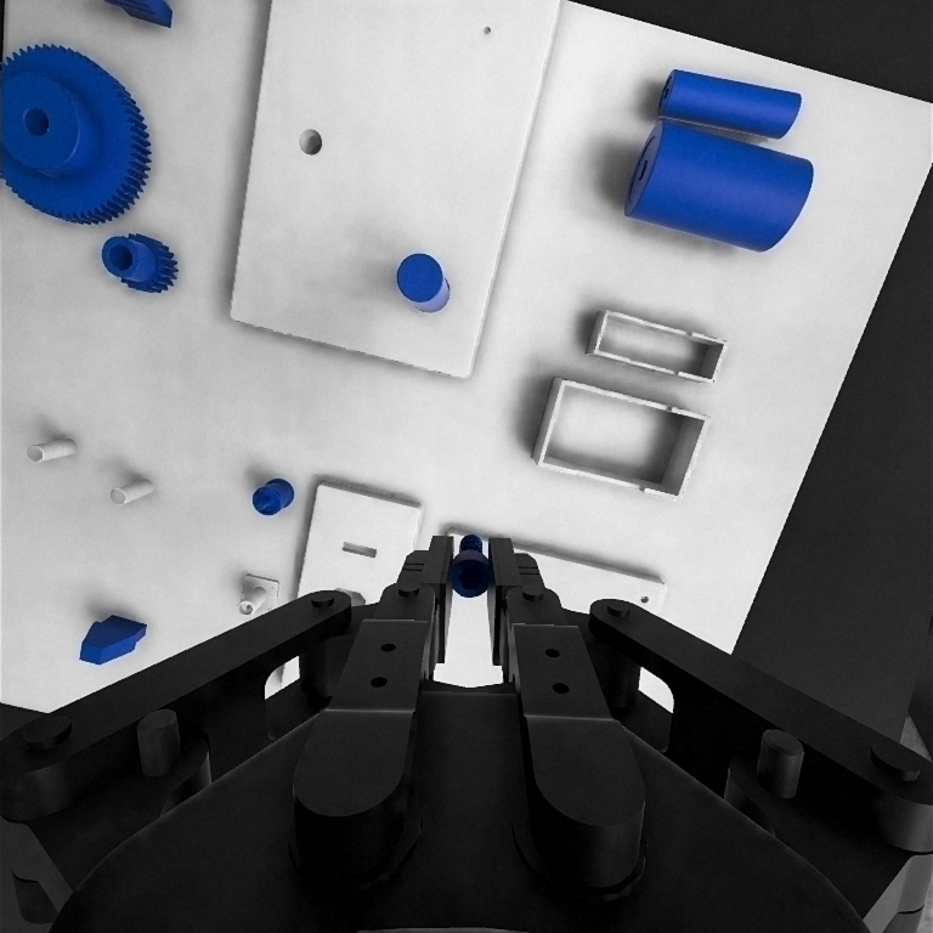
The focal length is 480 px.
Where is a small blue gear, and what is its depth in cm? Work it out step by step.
Position in the image: (146, 270)
Edge pixels: (131, 287), (148, 237)
Size in the image = √((148 − 131)² + (287 − 237)²) = 53 px
Actual size ≈ 2.3 cm
Depth = focal length × actual size ÷ size in the image = 480 × 2.3 ÷ 53 = 20.8 cm
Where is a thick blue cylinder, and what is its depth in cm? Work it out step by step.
Position in the image: (761, 179)
Edge pixels: (635, 166), (801, 211)
Size in the image = √((801 − 635)² + (211 − 166)²) = 172 px
Actual size ≈ 6.3 cm
Depth = focal length × actual size ÷ size in the image = 480 × 6.3 ÷ 172 = 17.6 cm
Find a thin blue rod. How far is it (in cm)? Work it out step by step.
Position in the image: (723, 95)
Edge pixels: (662, 92), (795, 118)
Size in the image = √((795 − 662)² + (118 − 92)²) = 136 px
Actual size ≈ 5.2 cm
Depth = focal length × actual size ÷ size in the image = 480 × 5.2 ÷ 136 = 18.4 cm
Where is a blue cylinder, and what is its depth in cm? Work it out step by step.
Position in the image: (434, 292)
Edge pixels: (408, 298), (439, 267)
Size in the image = √((439 − 408)² + (298 − 267)²) = 44 px
Actual size ≈ 1.5 cm
Depth = focal length × actual size ÷ size in the image = 480 × 1.5 ÷ 44 = 16.4 cm
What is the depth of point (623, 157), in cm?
20.3
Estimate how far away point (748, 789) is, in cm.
7.0
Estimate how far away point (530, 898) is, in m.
0.05
